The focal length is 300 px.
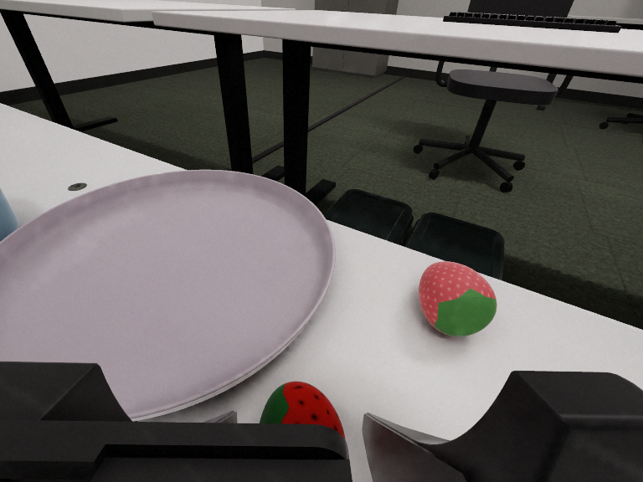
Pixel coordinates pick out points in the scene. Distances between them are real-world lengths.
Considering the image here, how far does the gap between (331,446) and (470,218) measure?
1547 mm

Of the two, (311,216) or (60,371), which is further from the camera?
(311,216)

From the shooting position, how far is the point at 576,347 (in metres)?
0.218

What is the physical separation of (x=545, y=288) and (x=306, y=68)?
3.661 feet

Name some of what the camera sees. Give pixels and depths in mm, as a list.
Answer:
- pink strawberry (466,313): 192 mm
- computer keyboard (521,18): 723 mm
- plate (191,299): 222 mm

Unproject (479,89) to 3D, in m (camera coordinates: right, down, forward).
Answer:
(0.729, -0.706, 1.435)

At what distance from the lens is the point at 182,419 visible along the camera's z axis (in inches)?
6.40

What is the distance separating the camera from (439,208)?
147.5cm

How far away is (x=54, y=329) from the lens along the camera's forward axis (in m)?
0.195

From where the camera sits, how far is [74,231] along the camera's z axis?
27.5 cm

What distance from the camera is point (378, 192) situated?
1.562 metres

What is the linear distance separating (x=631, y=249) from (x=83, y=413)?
182.7 cm

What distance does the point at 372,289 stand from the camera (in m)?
0.248

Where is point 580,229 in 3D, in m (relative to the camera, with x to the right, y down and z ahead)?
(1.158, -0.051, 1.405)

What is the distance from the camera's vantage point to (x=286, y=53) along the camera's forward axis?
0.935 meters

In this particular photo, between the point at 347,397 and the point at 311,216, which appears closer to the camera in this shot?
the point at 347,397

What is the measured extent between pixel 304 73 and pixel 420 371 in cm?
101.8

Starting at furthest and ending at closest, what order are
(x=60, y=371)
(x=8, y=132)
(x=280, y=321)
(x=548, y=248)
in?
(x=548, y=248), (x=8, y=132), (x=280, y=321), (x=60, y=371)
